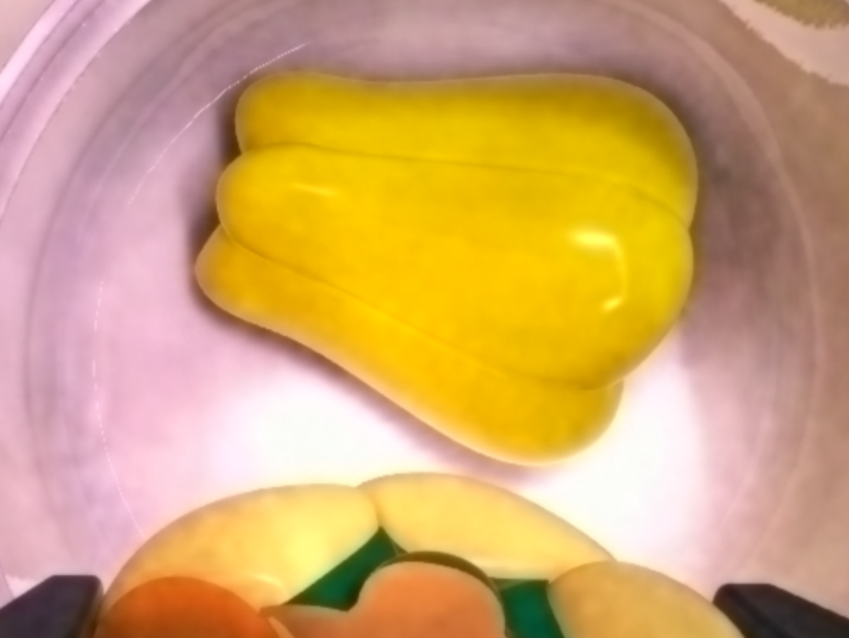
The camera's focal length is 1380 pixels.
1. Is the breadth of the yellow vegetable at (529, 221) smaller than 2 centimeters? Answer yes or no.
no
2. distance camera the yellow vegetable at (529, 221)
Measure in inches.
6.3 inches
